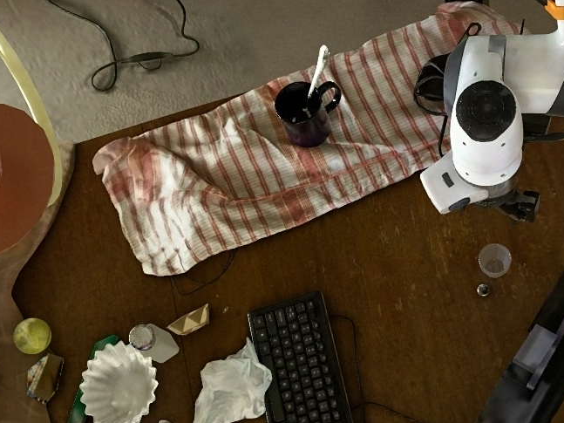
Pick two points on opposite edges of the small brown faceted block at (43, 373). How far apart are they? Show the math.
Real span ≈ 8.5 cm
Edges: (38, 400), (48, 353)
Apparent span = sqrt((48 - 38)^2 + (400 - 353)^2) = 48 px
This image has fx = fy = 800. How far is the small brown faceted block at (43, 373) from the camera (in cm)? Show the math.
Distance = focal length * real span / apparent span = 800 * 8.5 / 48 = 141.7 cm
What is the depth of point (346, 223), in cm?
140.6
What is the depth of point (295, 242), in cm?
141.6
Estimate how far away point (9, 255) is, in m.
1.516
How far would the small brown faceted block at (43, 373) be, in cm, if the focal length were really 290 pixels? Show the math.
Distance = focal length * real span / apparent span = 290 * 8.5 / 48 = 51.4 cm
